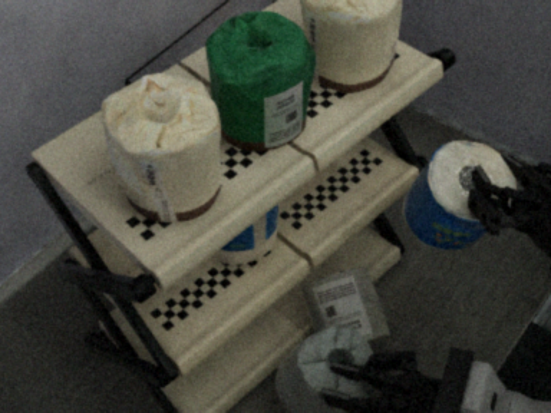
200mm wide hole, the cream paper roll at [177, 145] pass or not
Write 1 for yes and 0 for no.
1

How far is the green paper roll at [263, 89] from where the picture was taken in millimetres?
777mm

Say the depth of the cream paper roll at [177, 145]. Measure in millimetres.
716mm

